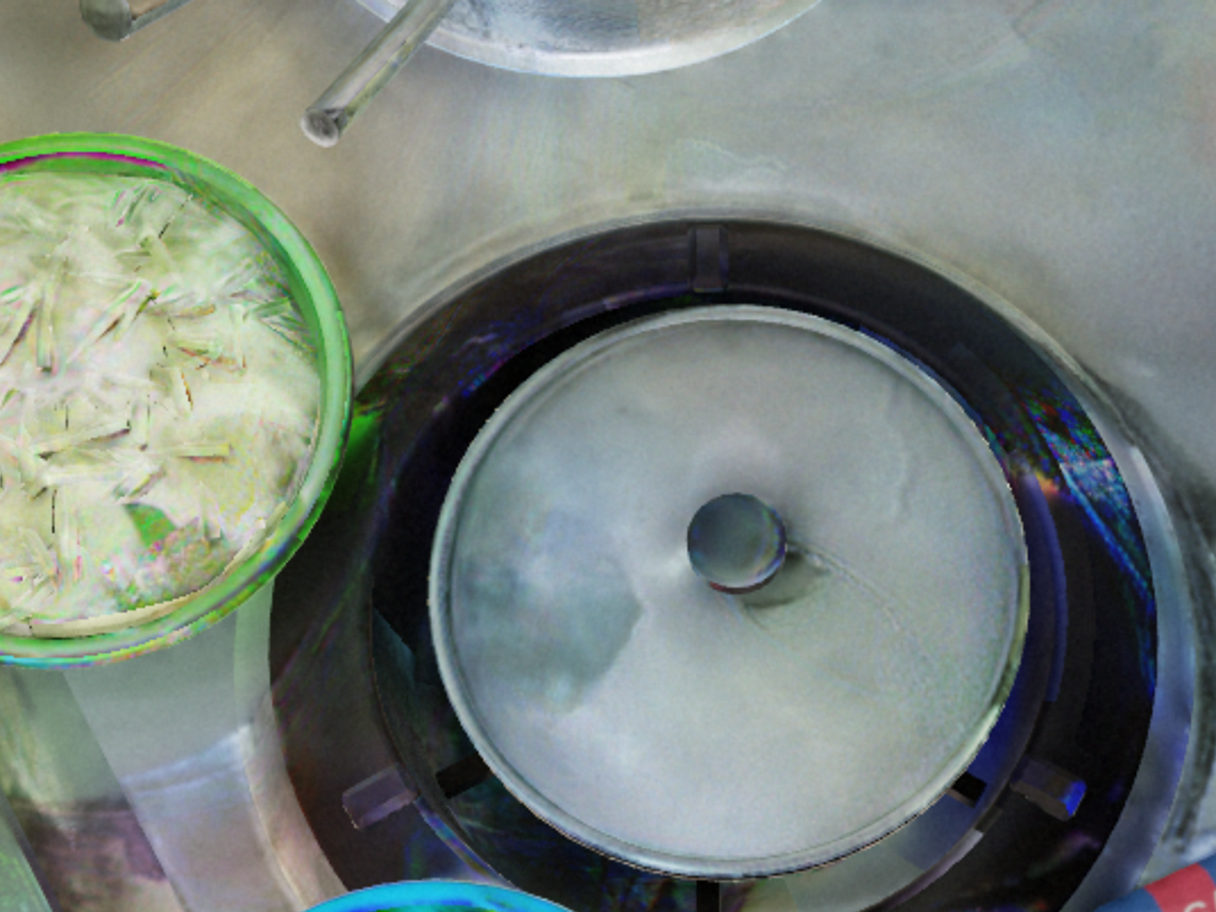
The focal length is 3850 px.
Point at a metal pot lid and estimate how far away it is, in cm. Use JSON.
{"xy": [838, 579], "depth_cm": 157.4}
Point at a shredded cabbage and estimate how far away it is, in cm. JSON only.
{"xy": [96, 352], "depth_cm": 160.1}
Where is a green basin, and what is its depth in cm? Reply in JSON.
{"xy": [289, 250], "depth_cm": 163.1}
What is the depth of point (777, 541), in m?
1.548
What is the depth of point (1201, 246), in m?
1.767
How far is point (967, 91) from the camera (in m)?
1.793
